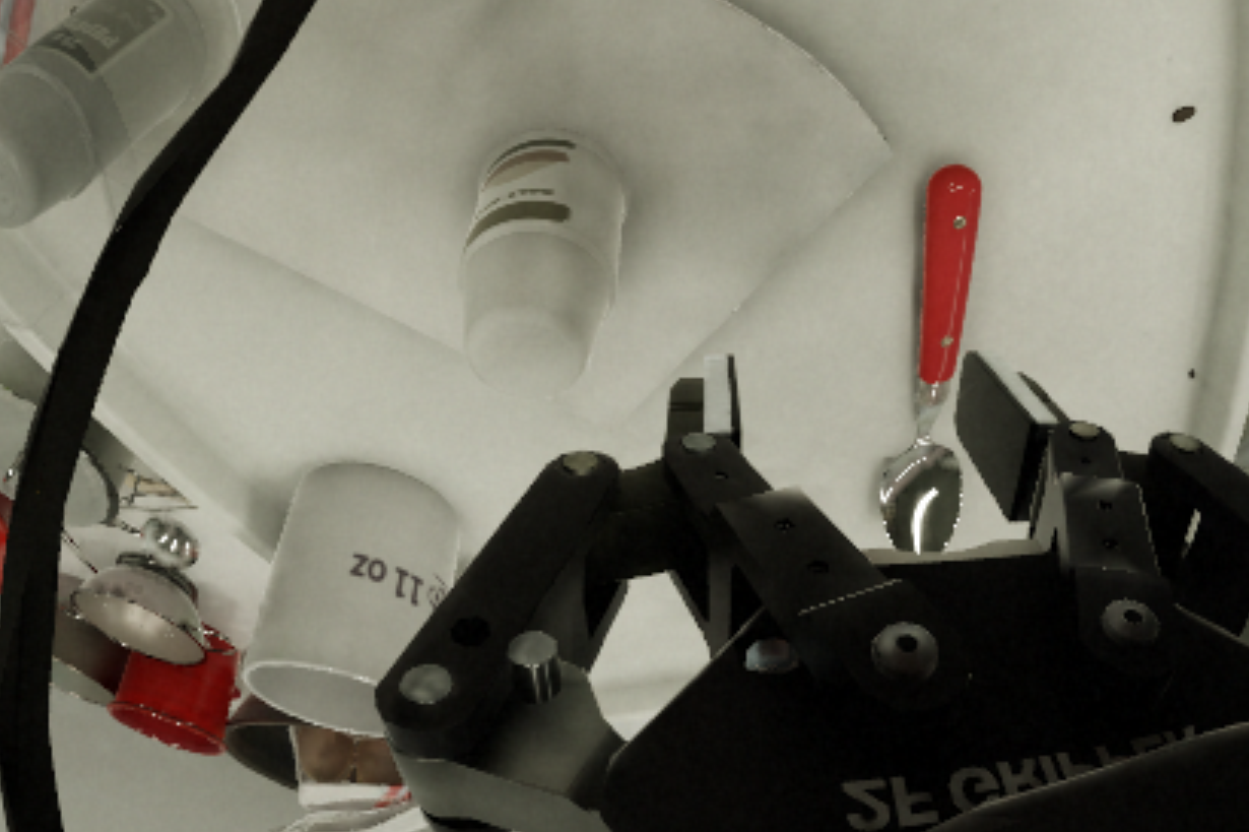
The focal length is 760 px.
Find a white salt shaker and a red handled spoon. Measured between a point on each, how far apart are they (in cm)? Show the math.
White salt shaker: at (513, 269), depth ≈ 16.0 cm
Red handled spoon: at (915, 504), depth ≈ 32.0 cm
Difference across the image ≈ 16.5 cm
Depth difference = 32.0 - 16.0 = 16.0 cm
Straight-line distance = √(difference across the image² + depth difference²) = √(16.5² + 16.0²) = 23.0 cm
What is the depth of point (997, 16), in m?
0.184
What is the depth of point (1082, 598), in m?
0.071
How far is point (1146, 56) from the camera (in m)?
0.190
